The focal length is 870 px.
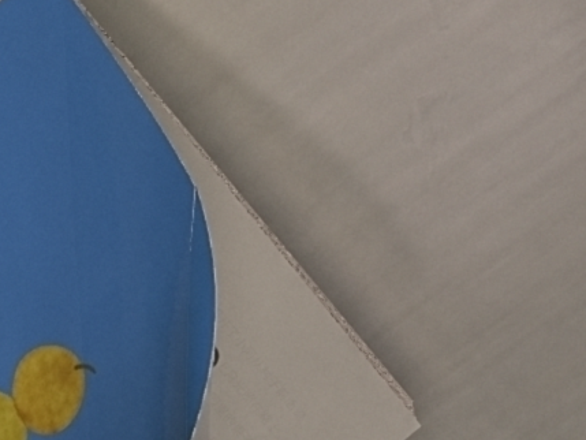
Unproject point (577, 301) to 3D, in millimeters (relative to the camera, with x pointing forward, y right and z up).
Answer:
(244, 77, -22)

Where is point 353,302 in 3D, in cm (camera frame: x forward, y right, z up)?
(23.7, 1.6, -2.2)

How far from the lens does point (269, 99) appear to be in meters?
0.23

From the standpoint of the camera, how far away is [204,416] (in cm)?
13.3

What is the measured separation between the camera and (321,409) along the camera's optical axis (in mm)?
216

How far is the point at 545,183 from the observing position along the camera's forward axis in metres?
0.24

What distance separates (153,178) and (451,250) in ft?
0.32

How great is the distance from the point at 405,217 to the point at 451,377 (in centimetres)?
4.6

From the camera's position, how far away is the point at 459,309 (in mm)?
241

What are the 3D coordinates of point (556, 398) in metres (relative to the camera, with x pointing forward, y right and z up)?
(0.247, 0.072, -0.049)

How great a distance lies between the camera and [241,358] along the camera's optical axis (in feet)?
0.70

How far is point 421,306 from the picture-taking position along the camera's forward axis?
0.24 meters

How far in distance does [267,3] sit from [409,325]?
0.09 m

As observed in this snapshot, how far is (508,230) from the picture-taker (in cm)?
24.0

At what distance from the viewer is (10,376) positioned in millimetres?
181
